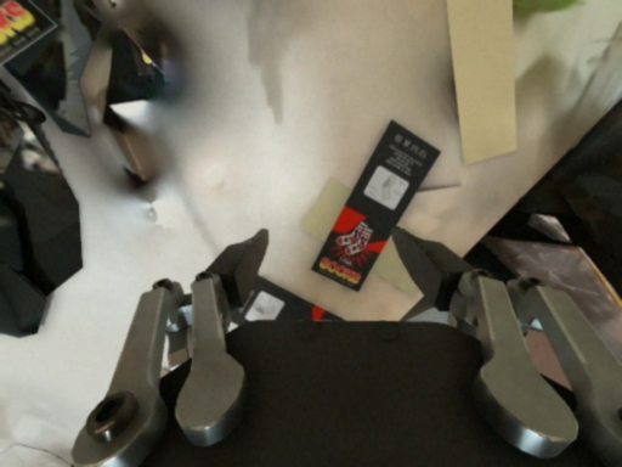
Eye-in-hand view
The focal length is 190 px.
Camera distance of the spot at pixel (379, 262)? approx. 22.6 cm
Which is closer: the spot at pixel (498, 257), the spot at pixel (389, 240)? the spot at pixel (389, 240)
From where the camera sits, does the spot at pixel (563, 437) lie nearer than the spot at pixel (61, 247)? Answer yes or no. yes
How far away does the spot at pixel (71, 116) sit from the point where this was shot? approx. 16.2 cm
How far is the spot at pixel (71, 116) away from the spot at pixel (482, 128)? approx. 39.3 cm
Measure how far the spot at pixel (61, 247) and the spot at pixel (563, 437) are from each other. approx. 33.3 cm
